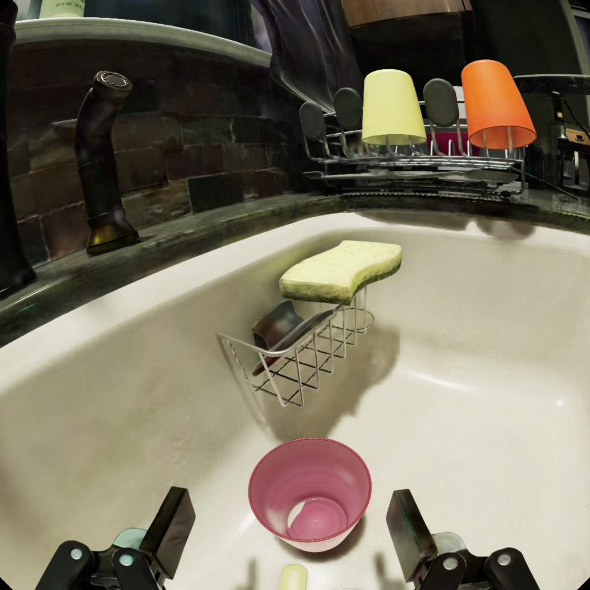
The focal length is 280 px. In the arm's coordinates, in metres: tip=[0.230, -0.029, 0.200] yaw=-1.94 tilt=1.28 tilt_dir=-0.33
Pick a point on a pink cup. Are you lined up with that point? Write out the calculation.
Pink cup: pixel (295, 471)
Spot straight below the gripper: (306, 546)
Error right in the image ~ -0.005 m
Error up in the image ~ 0.056 m
Image right, in the arm's axes = (cos(yaw), sin(yaw)) = (cos(-1.94), sin(-1.94)) = (-0.361, -0.933)
Image up, in the arm's axes = (-sin(yaw), cos(yaw)) = (0.933, -0.361)
Move = error right * image right + error up * image up = -0.005 * (-0.361, -0.933) + 0.056 * (0.933, -0.361) = (0.054, -0.016) m
New position = tip + move = (0.230, -0.029) + (0.054, -0.016) = (0.284, -0.045) m
Length of the move = sqrt(0.054**2 + (-0.016)**2) = 0.056 m
Lined up (within 0.02 m)? 0.056 >= 0.02, so no
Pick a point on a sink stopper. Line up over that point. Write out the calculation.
Sink stopper: pixel (286, 326)
Spot straight below the gripper: (306, 546)
Error right in the image ~ -0.003 m
Error up in the image ~ 0.123 m
Image right, in the arm's axes = (cos(yaw), sin(yaw)) = (cos(-1.94), sin(-1.94)) = (-0.361, -0.933)
Image up, in the arm's axes = (-sin(yaw), cos(yaw)) = (0.933, -0.361)
Move = error right * image right + error up * image up = -0.003 * (-0.361, -0.933) + 0.123 * (0.933, -0.361) = (0.116, -0.042) m
New position = tip + move = (0.230, -0.029) + (0.116, -0.042) = (0.346, -0.071) m
Length of the move = sqrt(0.116**2 + (-0.042)**2) = 0.123 m
Lined up already (within 0.02 m)? 0.123 >= 0.02, so no
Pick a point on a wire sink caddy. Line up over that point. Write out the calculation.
Wire sink caddy: pixel (330, 325)
Spot straight below the gripper: (306, 546)
Error right in the image ~ 0.031 m
Error up in the image ~ 0.123 m
Image right, in the arm's axes = (cos(yaw), sin(yaw)) = (cos(-1.94), sin(-1.94)) = (-0.361, -0.933)
Image up, in the arm's axes = (-sin(yaw), cos(yaw)) = (0.933, -0.361)
Move = error right * image right + error up * image up = 0.031 * (-0.361, -0.933) + 0.123 * (0.933, -0.361) = (0.104, -0.073) m
New position = tip + move = (0.230, -0.029) + (0.104, -0.073) = (0.334, -0.102) m
Length of the move = sqrt(0.104**2 + (-0.073)**2) = 0.127 m
Lined up already (within 0.02 m)? 0.127 >= 0.02, so no
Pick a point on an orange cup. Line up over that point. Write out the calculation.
Orange cup: pixel (484, 101)
Spot straight below the gripper: (306, 546)
Error right in the image ~ 0.200 m
Error up in the image ~ 0.170 m
Image right, in the arm's axes = (cos(yaw), sin(yaw)) = (cos(-1.94), sin(-1.94)) = (-0.361, -0.933)
Image up, in the arm's axes = (-sin(yaw), cos(yaw)) = (0.933, -0.361)
Move = error right * image right + error up * image up = 0.200 * (-0.361, -0.933) + 0.170 * (0.933, -0.361) = (0.086, -0.248) m
New position = tip + move = (0.230, -0.029) + (0.086, -0.248) = (0.316, -0.277) m
Length of the move = sqrt(0.086**2 + (-0.248)**2) = 0.262 m
Lined up already (within 0.02 m)? 0.262 >= 0.02, so no
